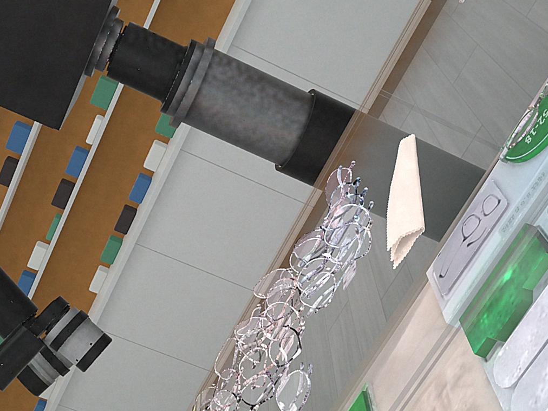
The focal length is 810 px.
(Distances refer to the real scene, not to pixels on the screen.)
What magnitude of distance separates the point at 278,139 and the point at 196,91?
15.9 cm

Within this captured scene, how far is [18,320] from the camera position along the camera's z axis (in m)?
1.43

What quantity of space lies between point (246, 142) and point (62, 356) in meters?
0.51

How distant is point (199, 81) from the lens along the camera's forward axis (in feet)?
4.25

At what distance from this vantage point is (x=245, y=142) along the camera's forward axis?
53.75 inches

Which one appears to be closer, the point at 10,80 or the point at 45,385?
the point at 10,80

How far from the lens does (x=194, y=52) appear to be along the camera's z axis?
1.32 meters

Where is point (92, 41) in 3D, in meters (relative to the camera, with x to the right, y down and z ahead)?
(-0.281, -0.254, 1.254)

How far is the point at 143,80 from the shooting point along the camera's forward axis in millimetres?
1321

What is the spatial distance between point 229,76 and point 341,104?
8.06 inches

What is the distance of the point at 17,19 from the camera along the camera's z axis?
123.5 cm

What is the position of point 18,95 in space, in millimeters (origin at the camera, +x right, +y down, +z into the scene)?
(-409, -177, 1290)

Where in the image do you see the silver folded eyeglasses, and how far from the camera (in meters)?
[356,237], 0.838 meters

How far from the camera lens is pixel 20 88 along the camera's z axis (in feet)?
4.22

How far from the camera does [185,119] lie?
1352 millimetres

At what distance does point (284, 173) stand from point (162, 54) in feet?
0.95

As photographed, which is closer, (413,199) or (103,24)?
(413,199)

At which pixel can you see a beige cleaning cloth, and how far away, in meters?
[406,199], 0.779 meters

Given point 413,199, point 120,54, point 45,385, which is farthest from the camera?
point 45,385
